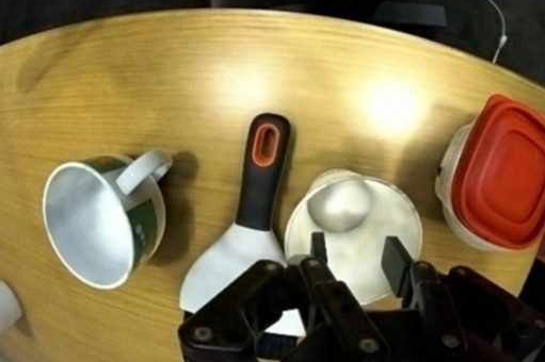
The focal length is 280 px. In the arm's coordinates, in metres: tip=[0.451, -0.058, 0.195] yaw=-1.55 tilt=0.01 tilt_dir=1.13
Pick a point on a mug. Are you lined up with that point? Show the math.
Mug: pixel (119, 223)
Spot straight below the gripper: (337, 202)
Offset right in the image ≈ -0.240 m
Offset up in the image ≈ -0.045 m
Image right, in the arm's axes = (cos(yaw), sin(yaw)) = (cos(-1.55), sin(-1.55)) = (0.021, -1.000)
Image up, in the arm's axes = (-sin(yaw), cos(yaw)) = (1.000, 0.021)
Move = offset right · image right + offset up · image up = -0.240 · (0.021, -1.000) + (-0.045) · (1.000, 0.021) = (-0.050, 0.239) m
Target = tip + move = (0.451, -0.058) + (-0.050, 0.239) = (0.401, 0.181) m
Distance to move = √((-0.050)² + 0.239²) = 0.244 m
Lined up (within 0.02 m)? 0.244 ≥ 0.02, so no
